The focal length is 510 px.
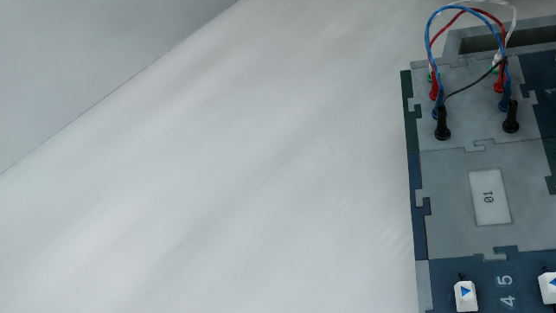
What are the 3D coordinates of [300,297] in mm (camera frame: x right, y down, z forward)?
(21, 131, 472)

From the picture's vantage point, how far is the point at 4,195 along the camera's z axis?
671 mm

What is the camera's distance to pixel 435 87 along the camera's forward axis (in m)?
0.441

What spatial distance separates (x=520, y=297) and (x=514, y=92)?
0.188m

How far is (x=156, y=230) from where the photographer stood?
0.569m

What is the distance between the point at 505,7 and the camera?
0.622m

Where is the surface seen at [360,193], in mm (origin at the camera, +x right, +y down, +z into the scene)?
(85, 38, 521)

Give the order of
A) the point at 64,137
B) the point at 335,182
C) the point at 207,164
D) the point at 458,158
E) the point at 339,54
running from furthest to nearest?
the point at 64,137 > the point at 339,54 > the point at 207,164 > the point at 335,182 > the point at 458,158

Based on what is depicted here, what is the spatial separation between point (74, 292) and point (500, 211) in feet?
1.406

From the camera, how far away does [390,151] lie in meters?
0.541

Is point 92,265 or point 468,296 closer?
point 468,296

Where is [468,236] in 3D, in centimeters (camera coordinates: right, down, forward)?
(14.2, 6.0, 36.6)

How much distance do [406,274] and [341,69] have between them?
11.28 inches

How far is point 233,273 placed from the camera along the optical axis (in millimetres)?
509

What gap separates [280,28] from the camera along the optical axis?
2.362ft

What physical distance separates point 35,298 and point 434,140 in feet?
1.436

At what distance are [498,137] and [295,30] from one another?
37.4 cm

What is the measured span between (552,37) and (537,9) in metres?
0.154

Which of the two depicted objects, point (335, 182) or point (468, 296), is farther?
point (335, 182)

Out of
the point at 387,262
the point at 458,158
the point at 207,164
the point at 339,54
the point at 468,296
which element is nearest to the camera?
the point at 468,296

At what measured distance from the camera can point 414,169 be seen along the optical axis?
41.5cm

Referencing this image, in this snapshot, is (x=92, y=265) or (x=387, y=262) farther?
(x=92, y=265)

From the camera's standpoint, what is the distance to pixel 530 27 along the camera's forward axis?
0.471m
